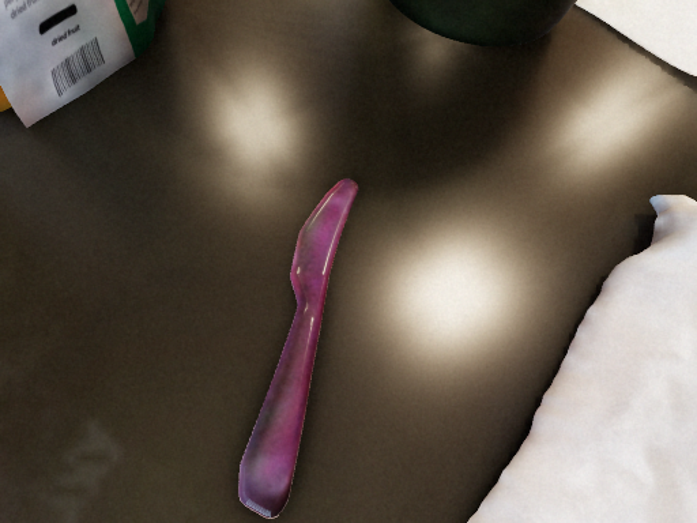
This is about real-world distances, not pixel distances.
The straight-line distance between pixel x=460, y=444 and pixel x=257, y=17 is 319 millimeters.
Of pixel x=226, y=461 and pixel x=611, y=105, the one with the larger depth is pixel x=611, y=105.
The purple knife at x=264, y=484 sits 172 millimeters from the camera.
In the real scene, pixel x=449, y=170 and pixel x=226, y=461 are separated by 208 millimeters, point to point.
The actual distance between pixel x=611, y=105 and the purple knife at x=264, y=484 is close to 346 millimeters.
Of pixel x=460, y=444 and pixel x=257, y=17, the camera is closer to pixel x=460, y=444.
